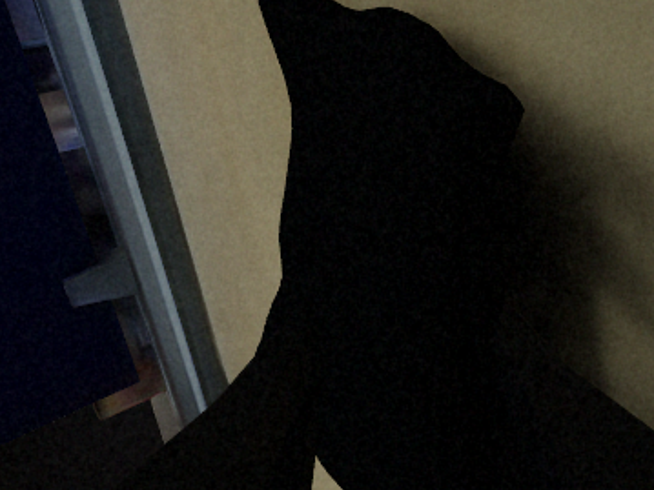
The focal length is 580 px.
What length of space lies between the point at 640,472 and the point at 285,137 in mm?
222

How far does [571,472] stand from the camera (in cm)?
5.6

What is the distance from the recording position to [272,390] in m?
0.084

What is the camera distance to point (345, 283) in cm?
18.3

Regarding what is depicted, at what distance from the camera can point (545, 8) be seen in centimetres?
9.5

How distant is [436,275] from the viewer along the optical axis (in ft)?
0.280

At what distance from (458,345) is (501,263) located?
0.014 m

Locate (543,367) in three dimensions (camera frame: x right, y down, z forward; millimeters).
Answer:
(29, 16, 76)

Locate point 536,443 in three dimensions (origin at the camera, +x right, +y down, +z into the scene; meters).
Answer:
(0.025, 0.023, 0.067)

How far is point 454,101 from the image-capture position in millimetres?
77

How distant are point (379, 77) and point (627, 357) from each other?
7.4 centimetres

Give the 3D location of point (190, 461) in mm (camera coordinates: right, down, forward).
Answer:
(-14, 23, 72)

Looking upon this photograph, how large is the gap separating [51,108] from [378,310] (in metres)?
0.936

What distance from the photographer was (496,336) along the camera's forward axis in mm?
86

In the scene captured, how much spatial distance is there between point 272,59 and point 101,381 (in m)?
0.647

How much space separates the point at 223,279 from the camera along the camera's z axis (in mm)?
574

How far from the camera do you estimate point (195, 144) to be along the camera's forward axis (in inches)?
18.55
